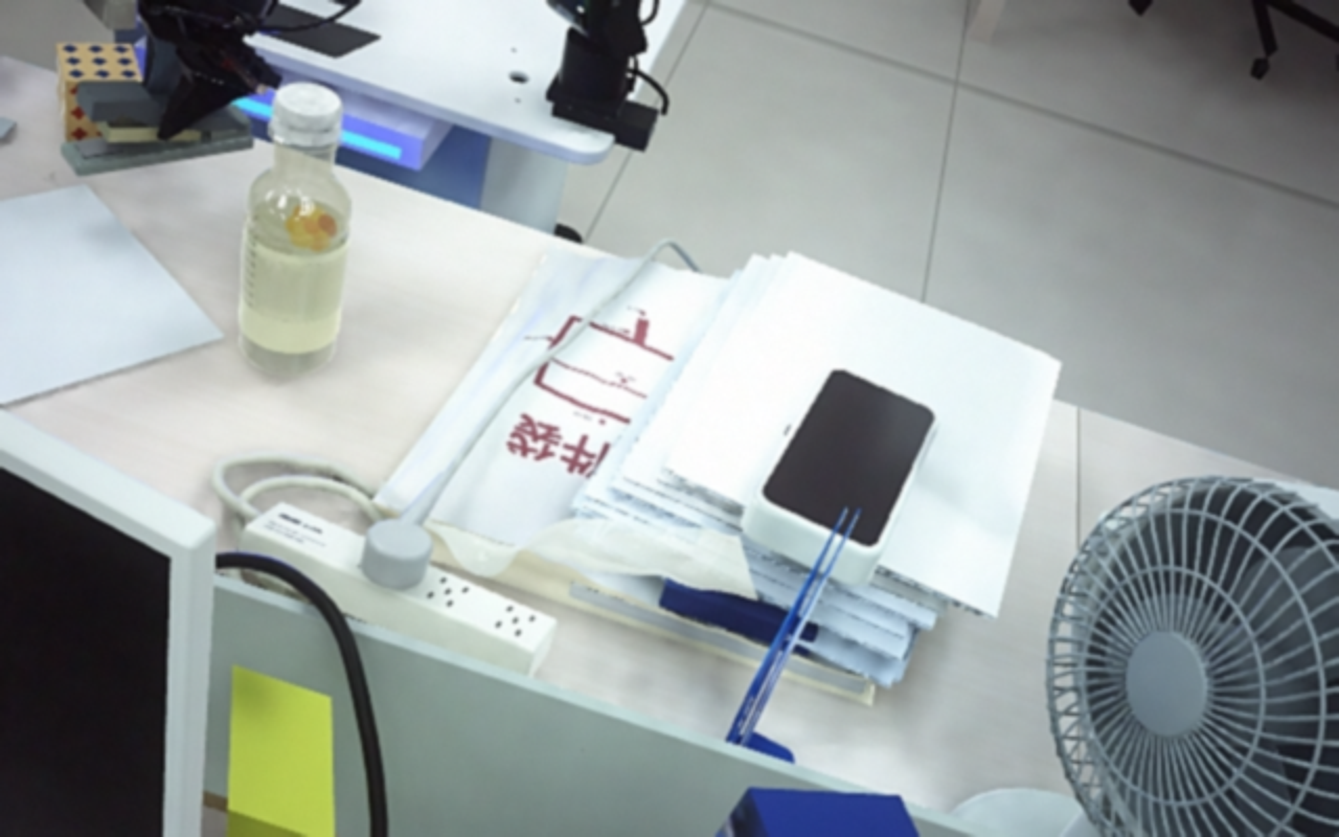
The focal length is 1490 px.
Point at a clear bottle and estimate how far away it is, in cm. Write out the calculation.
Pixel: (304, 195)
Edge pixels: (242, 244), (348, 255)
Span in the image = sqrt((348 - 242)^2 + (255 - 244)^2) = 107 px
Actual span ≈ 6.7 cm
Distance from the camera = focal length * actual span / span in the image = 1490 * 6.7 / 107 = 93.3 cm
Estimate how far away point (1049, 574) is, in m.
1.041
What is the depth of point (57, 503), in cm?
31.9
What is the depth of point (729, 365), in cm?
99.7
